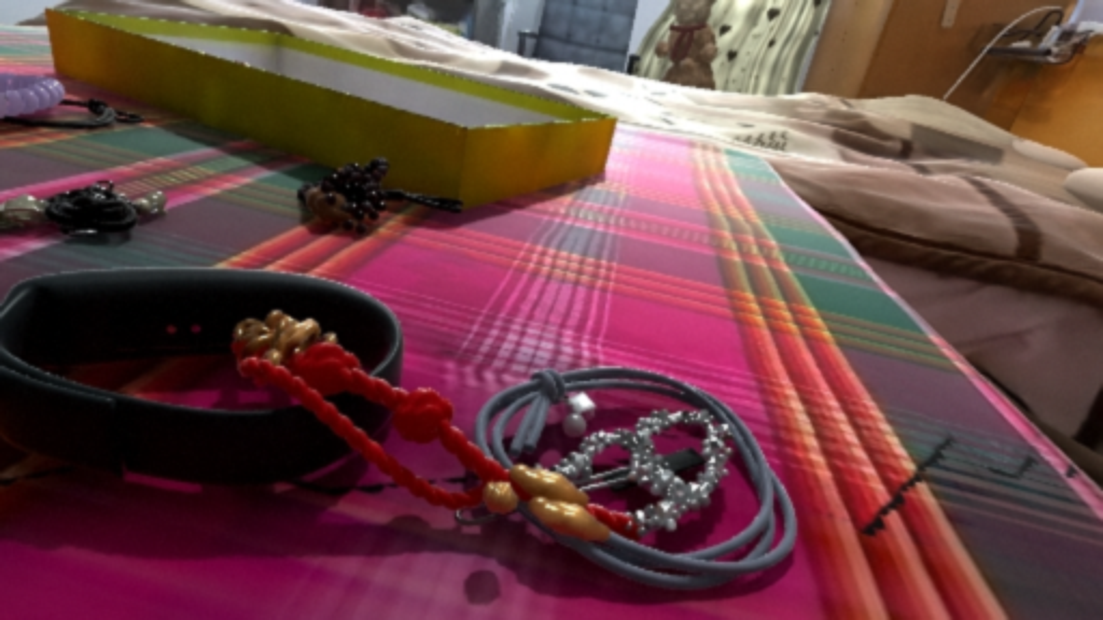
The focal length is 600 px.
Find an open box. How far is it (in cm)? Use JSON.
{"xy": [130, 54], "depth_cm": 30.7}
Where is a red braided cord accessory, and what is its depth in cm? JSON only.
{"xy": [261, 345], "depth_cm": 10.0}
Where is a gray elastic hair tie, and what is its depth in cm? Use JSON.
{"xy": [520, 397], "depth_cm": 11.7}
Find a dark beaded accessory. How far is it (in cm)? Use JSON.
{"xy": [339, 188], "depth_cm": 21.2}
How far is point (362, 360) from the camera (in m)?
0.12
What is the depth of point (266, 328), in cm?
10.3
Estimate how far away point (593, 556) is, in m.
0.09
